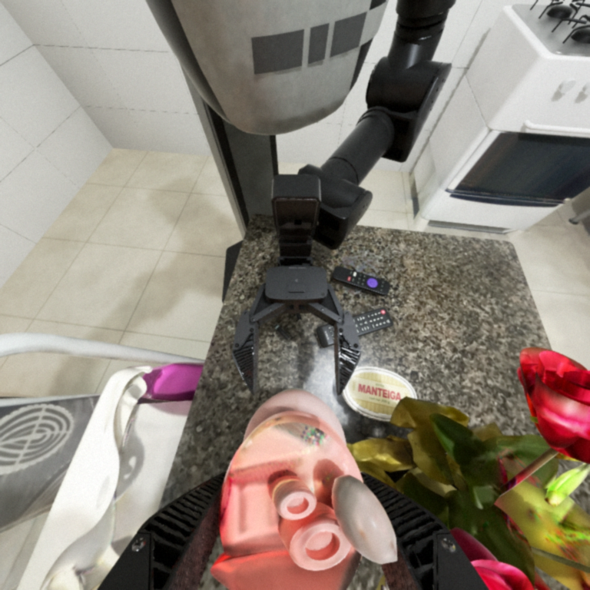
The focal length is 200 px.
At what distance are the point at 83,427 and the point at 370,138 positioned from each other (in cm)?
68.3

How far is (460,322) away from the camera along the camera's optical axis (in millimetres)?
454

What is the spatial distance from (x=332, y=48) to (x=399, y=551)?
385 millimetres

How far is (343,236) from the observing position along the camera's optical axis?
0.321 metres

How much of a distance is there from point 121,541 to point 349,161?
0.690m

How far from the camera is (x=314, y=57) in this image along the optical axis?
0.683 ft

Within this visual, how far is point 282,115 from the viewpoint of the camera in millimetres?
244

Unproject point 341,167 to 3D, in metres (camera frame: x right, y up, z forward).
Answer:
(0.076, 0.210, 0.330)

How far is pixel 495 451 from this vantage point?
0.194 meters

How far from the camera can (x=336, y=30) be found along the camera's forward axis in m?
0.200

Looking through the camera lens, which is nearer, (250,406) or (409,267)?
(250,406)

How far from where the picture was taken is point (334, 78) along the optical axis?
0.240m

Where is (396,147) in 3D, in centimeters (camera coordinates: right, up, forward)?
(20.0, 29.0, 39.6)

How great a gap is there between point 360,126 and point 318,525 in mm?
501

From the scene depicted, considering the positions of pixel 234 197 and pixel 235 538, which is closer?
pixel 235 538

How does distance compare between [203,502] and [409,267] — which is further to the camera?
[409,267]

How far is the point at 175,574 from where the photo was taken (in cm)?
7.4

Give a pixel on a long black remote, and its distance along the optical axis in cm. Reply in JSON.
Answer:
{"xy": [364, 324], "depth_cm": 42.9}
